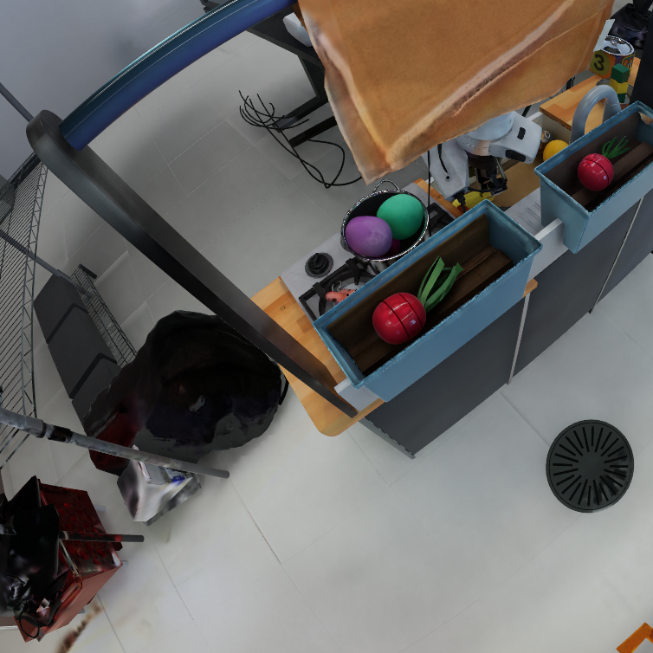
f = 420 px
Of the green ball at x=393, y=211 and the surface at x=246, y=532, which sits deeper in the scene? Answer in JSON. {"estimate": "surface at x=246, y=532"}
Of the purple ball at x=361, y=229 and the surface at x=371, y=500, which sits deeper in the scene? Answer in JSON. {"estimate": "surface at x=371, y=500"}
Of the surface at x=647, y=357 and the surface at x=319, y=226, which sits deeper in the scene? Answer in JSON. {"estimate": "surface at x=319, y=226"}
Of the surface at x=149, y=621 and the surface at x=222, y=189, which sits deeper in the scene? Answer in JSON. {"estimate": "surface at x=222, y=189"}
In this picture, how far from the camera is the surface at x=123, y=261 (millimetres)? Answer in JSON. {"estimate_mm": 1890}
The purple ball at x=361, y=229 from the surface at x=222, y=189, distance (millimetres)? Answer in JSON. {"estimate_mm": 1477}
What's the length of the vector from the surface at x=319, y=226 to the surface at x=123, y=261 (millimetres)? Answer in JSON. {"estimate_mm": 1037}
